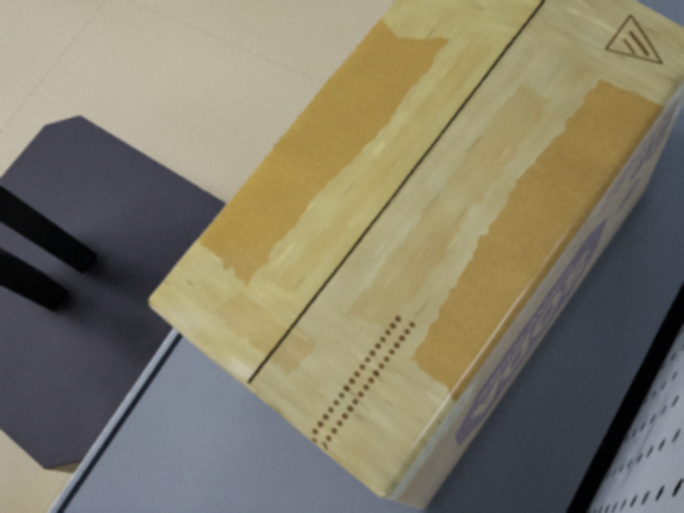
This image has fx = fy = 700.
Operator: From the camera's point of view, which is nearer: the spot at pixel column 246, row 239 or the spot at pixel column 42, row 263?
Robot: the spot at pixel column 246, row 239
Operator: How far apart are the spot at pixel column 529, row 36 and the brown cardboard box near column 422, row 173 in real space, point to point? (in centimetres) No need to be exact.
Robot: 9 centimetres
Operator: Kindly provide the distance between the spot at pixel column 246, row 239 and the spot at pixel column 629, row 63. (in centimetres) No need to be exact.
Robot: 20 centimetres
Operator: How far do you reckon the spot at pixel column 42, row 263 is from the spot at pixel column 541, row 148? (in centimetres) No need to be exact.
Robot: 135 centimetres
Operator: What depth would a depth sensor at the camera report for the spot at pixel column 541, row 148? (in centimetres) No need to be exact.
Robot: 32 centimetres
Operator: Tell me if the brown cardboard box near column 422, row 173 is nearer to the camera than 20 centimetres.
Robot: no
